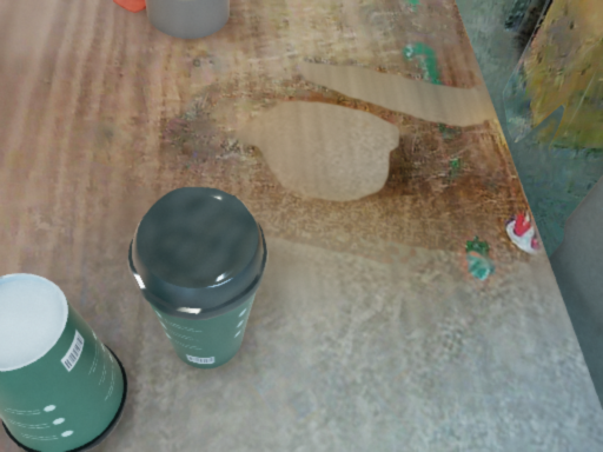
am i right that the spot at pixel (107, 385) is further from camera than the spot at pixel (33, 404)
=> yes
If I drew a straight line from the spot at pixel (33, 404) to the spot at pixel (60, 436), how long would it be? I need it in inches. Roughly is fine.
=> approximately 2 inches
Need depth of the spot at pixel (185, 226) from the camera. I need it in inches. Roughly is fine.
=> approximately 14 inches
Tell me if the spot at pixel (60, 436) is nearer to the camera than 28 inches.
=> yes
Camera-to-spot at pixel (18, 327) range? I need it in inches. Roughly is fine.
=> approximately 13 inches
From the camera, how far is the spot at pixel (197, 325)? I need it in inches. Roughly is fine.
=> approximately 15 inches
